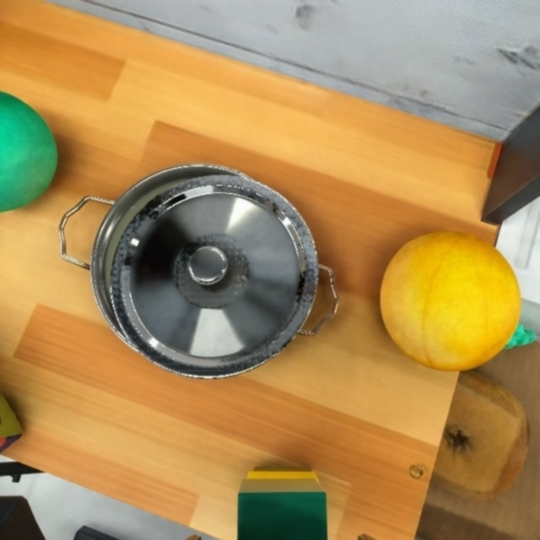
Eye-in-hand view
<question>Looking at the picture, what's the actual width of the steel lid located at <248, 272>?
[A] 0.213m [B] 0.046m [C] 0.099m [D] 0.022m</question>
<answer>[C]</answer>
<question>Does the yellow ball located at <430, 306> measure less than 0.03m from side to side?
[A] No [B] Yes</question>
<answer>[A]</answer>
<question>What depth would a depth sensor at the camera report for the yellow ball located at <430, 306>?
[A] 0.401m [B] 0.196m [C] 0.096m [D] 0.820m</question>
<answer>[B]</answer>
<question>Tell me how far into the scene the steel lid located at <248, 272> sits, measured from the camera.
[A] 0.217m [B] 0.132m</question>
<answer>[A]</answer>
